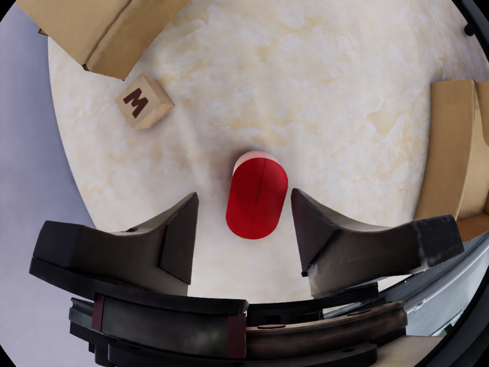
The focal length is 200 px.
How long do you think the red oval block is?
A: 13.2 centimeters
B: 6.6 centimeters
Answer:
B
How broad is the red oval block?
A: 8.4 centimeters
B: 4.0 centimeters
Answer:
B
